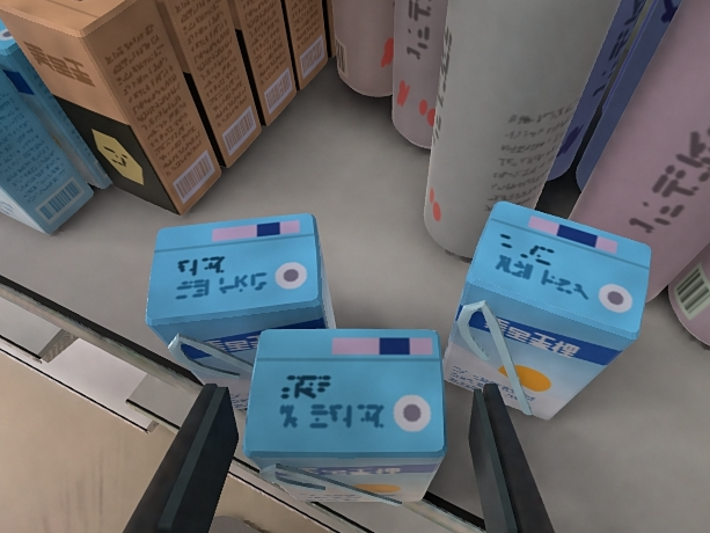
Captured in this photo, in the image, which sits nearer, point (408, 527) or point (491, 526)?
point (491, 526)

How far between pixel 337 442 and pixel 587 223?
0.484 feet

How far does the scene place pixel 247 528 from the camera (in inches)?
37.36

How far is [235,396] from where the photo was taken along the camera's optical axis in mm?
195

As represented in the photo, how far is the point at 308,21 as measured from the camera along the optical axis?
11.98 inches

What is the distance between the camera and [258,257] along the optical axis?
14.8 centimetres

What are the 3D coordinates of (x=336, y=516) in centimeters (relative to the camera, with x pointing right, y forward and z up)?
(-2.1, 55.0, -29.2)

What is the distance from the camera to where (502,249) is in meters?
0.146

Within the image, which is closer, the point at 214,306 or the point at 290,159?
the point at 214,306

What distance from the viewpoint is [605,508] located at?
18.0 centimetres

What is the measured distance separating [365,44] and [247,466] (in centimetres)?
50.1

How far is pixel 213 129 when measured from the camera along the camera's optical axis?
0.266 m

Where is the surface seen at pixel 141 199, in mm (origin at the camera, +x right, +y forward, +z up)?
(-121, 281, 38)

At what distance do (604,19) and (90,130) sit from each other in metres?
0.226

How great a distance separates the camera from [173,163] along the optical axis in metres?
0.249

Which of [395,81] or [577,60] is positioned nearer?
[577,60]

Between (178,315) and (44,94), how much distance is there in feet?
0.541

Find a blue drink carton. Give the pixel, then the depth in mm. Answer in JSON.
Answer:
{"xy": [34, 168], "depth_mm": 246}
